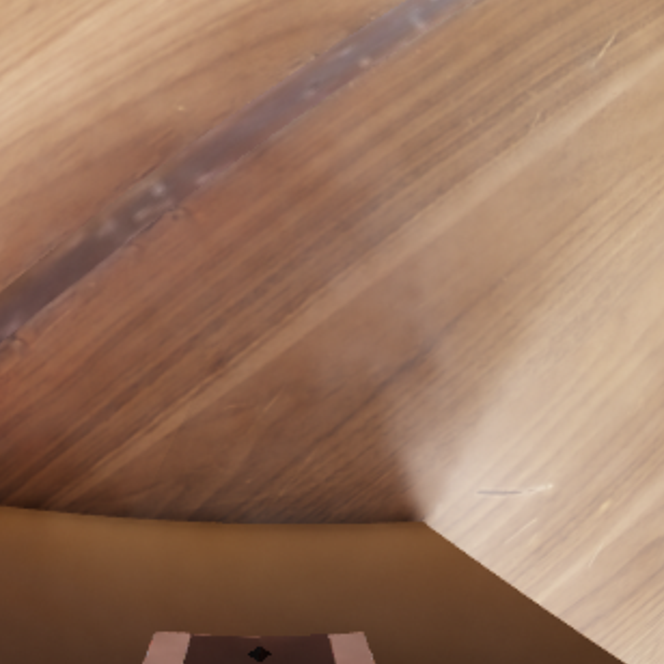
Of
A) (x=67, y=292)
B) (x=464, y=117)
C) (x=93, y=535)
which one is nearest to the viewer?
(x=93, y=535)

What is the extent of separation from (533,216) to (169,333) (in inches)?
6.69

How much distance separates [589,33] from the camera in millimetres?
273

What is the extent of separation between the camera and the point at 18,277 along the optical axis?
24.1cm

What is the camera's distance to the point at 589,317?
0.895 feet

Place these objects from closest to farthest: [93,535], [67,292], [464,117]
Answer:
[93,535]
[67,292]
[464,117]

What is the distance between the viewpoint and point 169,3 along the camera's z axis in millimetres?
248

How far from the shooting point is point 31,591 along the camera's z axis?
13.9cm

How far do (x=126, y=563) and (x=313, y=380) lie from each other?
0.111m

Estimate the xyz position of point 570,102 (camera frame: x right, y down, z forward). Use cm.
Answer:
(11.9, -10.9, 27.1)

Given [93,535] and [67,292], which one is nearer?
[93,535]

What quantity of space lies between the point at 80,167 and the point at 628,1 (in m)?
0.296

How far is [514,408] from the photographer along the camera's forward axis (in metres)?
0.268

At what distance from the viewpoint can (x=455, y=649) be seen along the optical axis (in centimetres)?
12.0

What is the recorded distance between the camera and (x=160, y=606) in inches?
5.59

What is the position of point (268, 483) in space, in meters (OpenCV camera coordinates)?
(-0.026, 0.065, 0.256)

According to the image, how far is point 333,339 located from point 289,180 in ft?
0.230

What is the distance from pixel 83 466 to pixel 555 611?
23.5cm

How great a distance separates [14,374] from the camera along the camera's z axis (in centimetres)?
24.2

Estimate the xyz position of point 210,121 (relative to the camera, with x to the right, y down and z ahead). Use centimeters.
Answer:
(-5.2, -9.1, 25.1)

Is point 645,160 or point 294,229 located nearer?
point 294,229

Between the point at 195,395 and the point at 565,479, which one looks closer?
the point at 195,395

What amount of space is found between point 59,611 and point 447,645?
0.091 meters
